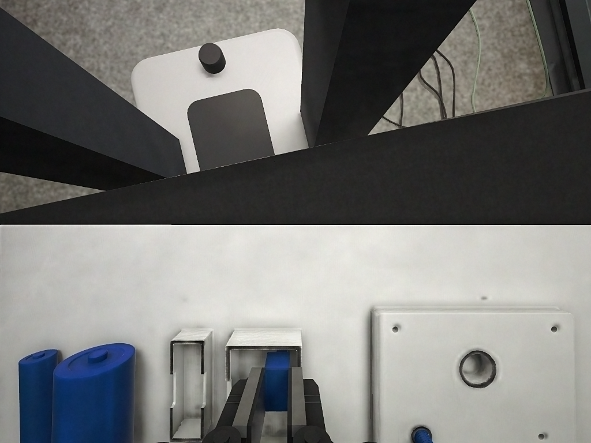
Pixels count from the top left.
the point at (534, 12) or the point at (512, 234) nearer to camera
the point at (512, 234)
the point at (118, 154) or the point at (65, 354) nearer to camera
the point at (65, 354)
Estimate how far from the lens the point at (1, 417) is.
about 143 mm
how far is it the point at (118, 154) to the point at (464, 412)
about 539 mm
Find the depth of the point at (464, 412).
about 135 mm
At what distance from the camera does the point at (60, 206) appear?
about 151 mm
